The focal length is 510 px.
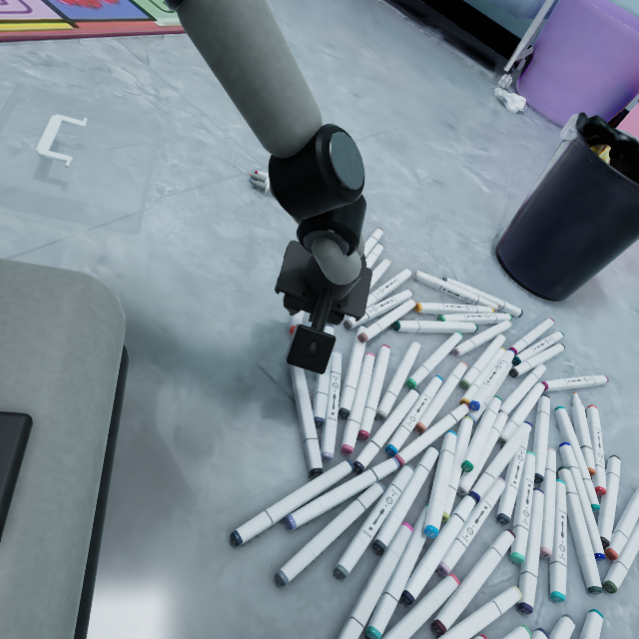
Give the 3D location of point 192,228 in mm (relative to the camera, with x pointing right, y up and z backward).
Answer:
(-180, 129, -726)

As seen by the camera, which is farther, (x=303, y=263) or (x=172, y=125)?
(x=172, y=125)

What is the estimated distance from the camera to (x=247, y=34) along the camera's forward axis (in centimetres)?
34.7

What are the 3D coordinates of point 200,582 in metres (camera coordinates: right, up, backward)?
(-0.102, -0.226, -0.440)

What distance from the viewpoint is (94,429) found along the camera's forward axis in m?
0.304

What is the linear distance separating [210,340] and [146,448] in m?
0.155

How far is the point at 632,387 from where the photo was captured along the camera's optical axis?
87.3cm

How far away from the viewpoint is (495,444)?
0.671 meters

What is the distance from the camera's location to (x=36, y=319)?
318 mm

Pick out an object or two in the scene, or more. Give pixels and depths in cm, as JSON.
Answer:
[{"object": "white marker", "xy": [505, 597], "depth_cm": 52.0}, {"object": "clear plastic sheet", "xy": [73, 155], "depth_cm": 67.9}, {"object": "black bin", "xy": [598, 201], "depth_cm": 80.6}]

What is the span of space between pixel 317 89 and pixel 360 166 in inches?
34.30

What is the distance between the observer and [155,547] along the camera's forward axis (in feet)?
1.460

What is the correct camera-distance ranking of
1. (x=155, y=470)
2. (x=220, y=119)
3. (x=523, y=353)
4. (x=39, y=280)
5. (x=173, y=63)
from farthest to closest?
(x=173, y=63), (x=220, y=119), (x=523, y=353), (x=155, y=470), (x=39, y=280)

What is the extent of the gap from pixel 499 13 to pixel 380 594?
2200 mm

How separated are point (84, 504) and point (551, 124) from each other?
183.4cm

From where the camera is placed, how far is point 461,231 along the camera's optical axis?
100.7 cm

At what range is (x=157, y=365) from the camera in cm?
56.2

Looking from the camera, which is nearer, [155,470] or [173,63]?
[155,470]
